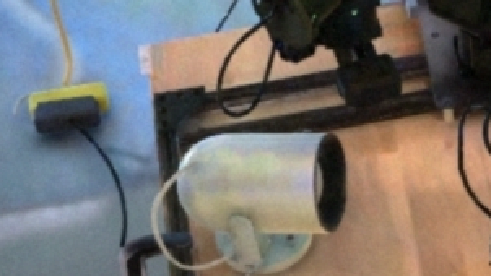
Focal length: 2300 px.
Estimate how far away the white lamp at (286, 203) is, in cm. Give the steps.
Actual size ≈ 17.8 cm
Endpoints: (180, 203), (346, 203)
Size in the image = 346 − 180 = 166 px
Depth = focal length × actual size ÷ size in the image = 2300 × 17.8 ÷ 166 = 246.6 cm
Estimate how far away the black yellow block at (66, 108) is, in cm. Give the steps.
Actual size ≈ 12.9 cm
Endpoints: (31, 115), (108, 102)
Size in the image = √((108 − 31)² + (115 − 102)²) = 78 px
Depth = focal length × actual size ÷ size in the image = 2300 × 12.9 ÷ 78 = 380.4 cm
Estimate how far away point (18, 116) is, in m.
3.863
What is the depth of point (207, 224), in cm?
245.4
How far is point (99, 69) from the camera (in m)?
3.914
